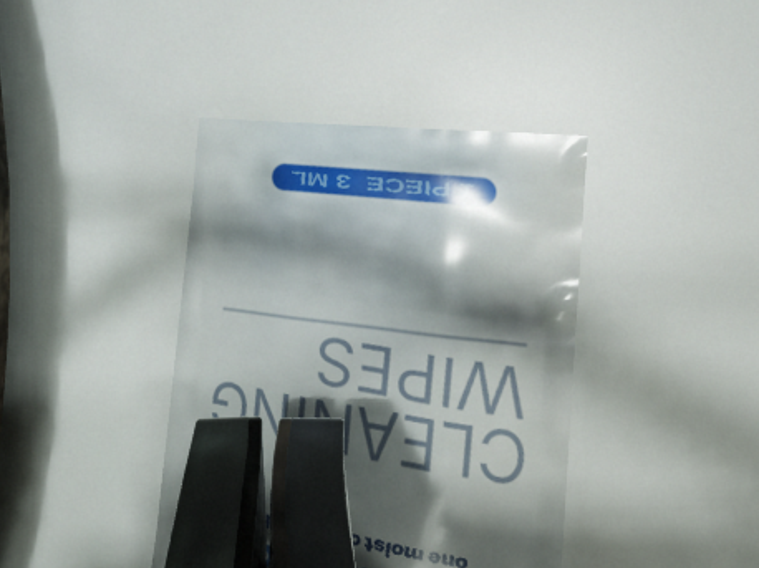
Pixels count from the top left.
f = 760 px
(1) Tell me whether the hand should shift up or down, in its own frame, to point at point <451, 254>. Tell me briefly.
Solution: The gripper should go up.
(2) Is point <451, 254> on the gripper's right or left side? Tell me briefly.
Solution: Point <451, 254>? right.
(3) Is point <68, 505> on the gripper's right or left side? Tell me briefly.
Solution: Point <68, 505>? left.
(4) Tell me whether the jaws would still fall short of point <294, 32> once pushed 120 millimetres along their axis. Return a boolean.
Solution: False
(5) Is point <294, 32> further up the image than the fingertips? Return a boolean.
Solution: True.
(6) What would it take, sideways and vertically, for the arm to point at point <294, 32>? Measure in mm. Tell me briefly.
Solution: Go 2 millimetres to the right and 41 millimetres up.
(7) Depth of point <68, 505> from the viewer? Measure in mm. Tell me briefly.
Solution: Roughly 123 millimetres from the viewpoint.
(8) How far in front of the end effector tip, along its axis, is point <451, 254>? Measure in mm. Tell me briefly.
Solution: Around 26 millimetres forward.
